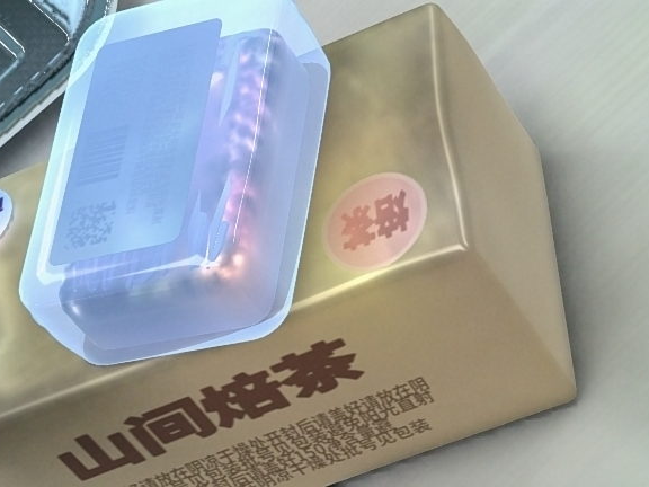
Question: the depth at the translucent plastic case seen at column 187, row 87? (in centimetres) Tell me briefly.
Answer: Depth: 61.2cm.

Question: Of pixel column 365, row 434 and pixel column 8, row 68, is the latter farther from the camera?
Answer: Yep

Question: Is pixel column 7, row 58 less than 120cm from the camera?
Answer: Yep

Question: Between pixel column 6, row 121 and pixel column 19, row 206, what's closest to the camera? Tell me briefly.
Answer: Pixel column 19, row 206, I think.

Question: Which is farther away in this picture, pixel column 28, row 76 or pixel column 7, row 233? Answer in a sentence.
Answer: Pixel column 28, row 76 lies farther out.

